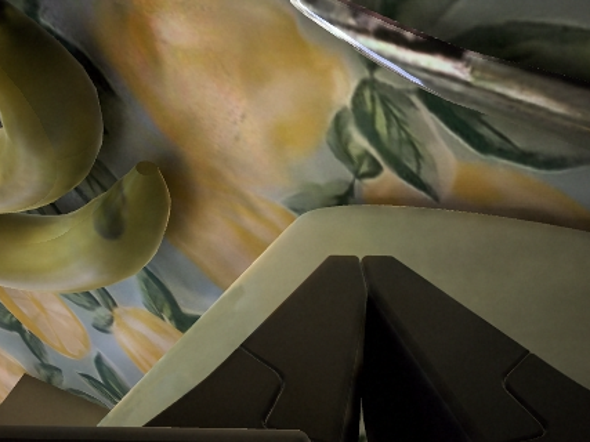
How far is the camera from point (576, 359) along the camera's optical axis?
0.163 meters

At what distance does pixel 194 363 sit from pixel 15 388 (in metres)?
0.371

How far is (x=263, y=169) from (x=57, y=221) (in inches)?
4.11

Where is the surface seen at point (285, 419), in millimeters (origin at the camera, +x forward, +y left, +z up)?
(60, 1, -15)

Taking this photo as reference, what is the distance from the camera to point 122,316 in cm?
38.9

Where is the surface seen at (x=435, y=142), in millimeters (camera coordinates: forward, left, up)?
(207, -36, 20)

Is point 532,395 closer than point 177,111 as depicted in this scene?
Yes

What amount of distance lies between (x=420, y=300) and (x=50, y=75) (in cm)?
18.7

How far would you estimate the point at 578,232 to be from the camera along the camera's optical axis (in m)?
0.191

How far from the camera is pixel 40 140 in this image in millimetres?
255

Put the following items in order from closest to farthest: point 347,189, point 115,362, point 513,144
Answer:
point 513,144 < point 347,189 < point 115,362

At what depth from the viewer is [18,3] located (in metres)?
0.266

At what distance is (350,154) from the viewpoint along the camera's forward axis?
0.227 m

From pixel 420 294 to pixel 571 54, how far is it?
101 millimetres

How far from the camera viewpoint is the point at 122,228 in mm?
271

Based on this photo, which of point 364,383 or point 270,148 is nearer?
point 364,383

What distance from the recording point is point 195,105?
250 mm

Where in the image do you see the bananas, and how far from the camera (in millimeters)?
[26, 158], 265 millimeters
